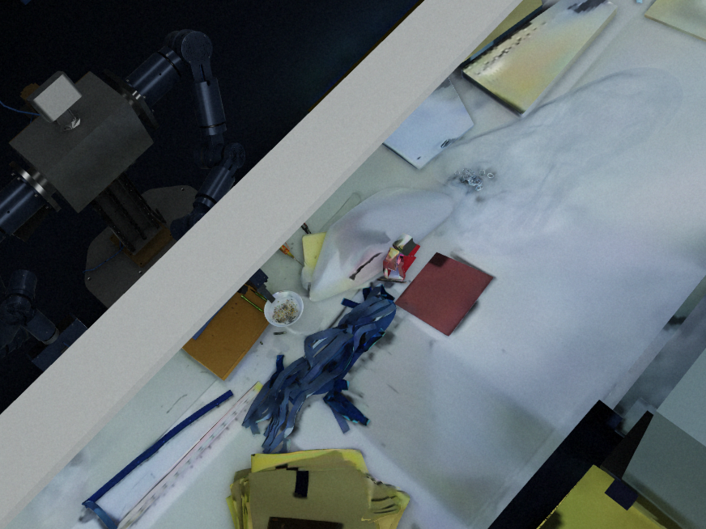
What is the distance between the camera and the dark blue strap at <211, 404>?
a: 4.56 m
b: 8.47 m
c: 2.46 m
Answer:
c
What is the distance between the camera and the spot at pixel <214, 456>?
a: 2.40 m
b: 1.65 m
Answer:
a
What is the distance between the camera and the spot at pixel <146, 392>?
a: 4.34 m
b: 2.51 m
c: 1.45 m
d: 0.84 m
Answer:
b
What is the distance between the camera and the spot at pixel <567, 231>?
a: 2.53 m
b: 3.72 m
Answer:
a
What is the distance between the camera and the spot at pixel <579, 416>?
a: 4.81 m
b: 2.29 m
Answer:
b
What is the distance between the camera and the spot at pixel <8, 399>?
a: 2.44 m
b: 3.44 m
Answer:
b
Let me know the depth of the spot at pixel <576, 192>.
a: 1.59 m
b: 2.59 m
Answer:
b
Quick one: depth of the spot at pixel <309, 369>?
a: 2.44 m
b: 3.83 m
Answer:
a
